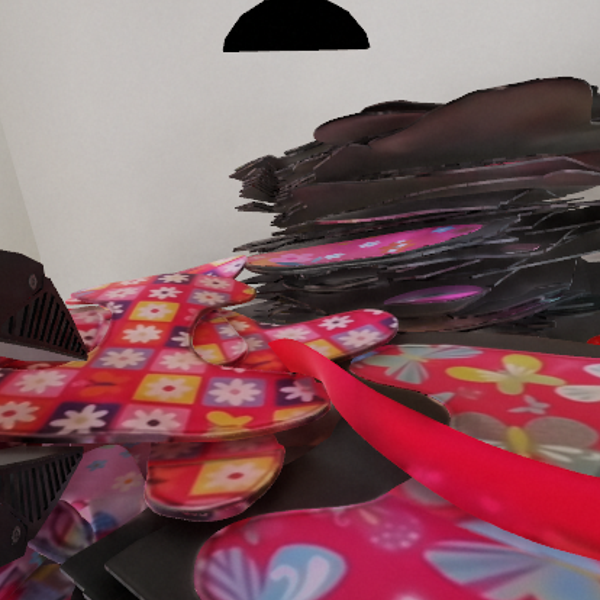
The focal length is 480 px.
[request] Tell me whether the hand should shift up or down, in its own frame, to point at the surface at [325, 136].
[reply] Up.
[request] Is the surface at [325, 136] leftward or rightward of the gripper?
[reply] Right.
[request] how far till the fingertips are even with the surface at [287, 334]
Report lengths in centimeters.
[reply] 8.9 cm.
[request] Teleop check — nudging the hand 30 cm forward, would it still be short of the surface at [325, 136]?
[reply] No.
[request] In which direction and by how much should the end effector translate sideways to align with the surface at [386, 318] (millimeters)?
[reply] 156 mm right.
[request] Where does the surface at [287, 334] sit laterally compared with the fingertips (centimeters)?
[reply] 9.9 cm right.
